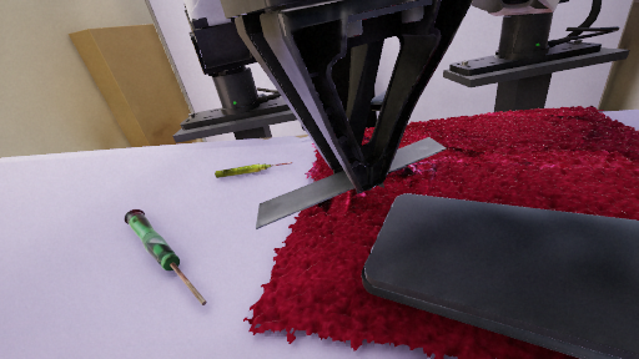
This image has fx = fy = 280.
How far away from the viewer does the grey metal blade @ (321, 191) sit?
0.124 m.
Determine the distance from point (546, 267) to point (386, 283).
0.067 m.
Say which is more distant from the camera: the small yellow-green screwdriver @ (255, 168) or point (386, 283).
The small yellow-green screwdriver @ (255, 168).
Is the distance from the camera to point (9, 30) smaller than the distance from the camera to the dark grey rounded slab @ (527, 258)?
No.
How far back from the lens is point (546, 267)?
0.116 m.
If I'm looking through this camera, how far away is point (345, 324)?
0.126 m.
does point (310, 307) sit closer to the lens than point (497, 291) does
No.
